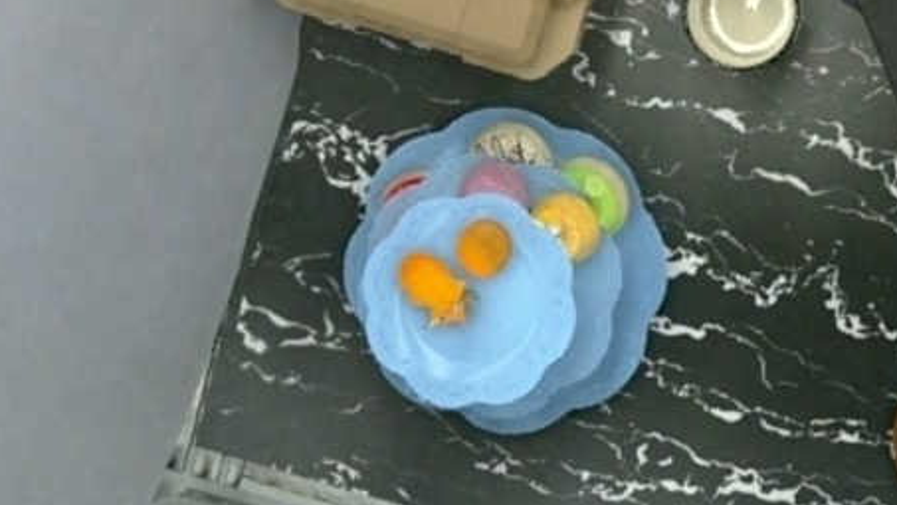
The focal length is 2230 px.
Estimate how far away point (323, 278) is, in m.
1.851
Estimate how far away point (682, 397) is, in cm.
182.4
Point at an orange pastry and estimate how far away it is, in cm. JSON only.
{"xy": [422, 276], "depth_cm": 161.5}
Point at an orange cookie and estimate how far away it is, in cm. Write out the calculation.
Location: (474, 252)
Edges: (463, 269), (504, 228)
Size in pixels = √((504 - 463)² + (269 - 228)²) = 58 px
Real size ≈ 4.3 cm
Distance from the camera = focal length × real size / size in pixels = 2230 × 4.3 / 58 = 165.3 cm
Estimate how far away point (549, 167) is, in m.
1.796
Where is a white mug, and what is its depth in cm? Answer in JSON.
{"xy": [747, 2], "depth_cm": 179.5}
